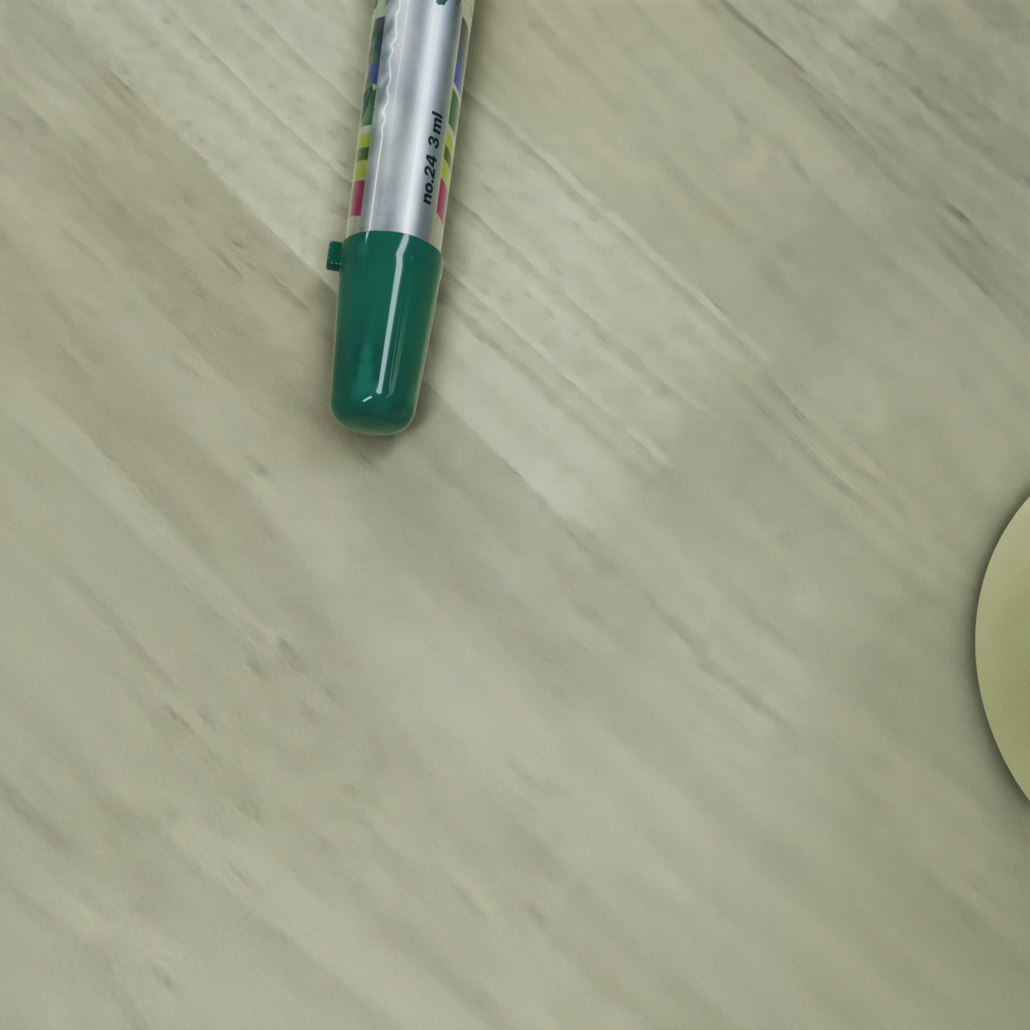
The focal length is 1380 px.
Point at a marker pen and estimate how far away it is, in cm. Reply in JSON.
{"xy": [401, 180], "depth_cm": 24.4}
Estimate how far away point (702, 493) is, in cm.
25.2
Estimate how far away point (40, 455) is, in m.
0.244
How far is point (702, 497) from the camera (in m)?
0.252
